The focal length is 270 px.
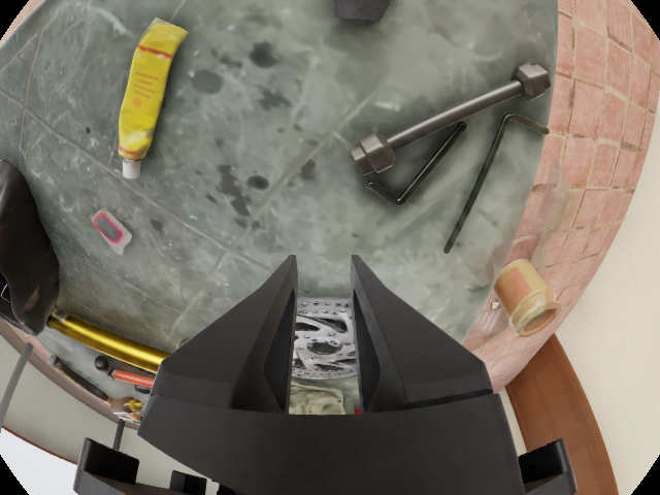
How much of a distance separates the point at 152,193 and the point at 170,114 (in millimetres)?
59

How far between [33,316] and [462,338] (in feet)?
1.624

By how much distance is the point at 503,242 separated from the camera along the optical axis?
0.611 ft

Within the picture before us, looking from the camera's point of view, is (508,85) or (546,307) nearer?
(508,85)

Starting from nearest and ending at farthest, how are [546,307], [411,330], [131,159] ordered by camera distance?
[411,330]
[131,159]
[546,307]

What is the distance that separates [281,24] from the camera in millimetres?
98

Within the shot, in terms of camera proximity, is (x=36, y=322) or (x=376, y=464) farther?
(x=36, y=322)

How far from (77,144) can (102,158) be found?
2.7 cm

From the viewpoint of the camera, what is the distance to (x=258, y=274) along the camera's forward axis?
207 mm

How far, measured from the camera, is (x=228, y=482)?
31mm

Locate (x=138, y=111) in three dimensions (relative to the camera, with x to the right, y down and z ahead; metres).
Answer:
(-0.111, -0.078, 0.114)

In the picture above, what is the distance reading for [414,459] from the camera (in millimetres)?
32

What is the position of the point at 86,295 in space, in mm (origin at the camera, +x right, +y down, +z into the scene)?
(-293, 58, 225)

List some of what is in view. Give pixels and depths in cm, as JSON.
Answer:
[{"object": "yellow tube", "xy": [164, 35], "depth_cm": 8.7}, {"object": "brake disc", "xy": [310, 307], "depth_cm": 22.2}, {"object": "gold bike pump", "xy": [95, 338], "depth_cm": 23.9}, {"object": "brown bottle", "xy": [117, 405], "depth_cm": 38.9}, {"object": "short hex key", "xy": [434, 157], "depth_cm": 14.0}]

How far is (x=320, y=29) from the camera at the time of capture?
101 mm

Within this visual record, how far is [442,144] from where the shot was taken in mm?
136

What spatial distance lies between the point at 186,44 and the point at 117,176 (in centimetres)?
10.4

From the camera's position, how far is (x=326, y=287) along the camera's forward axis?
0.217 m
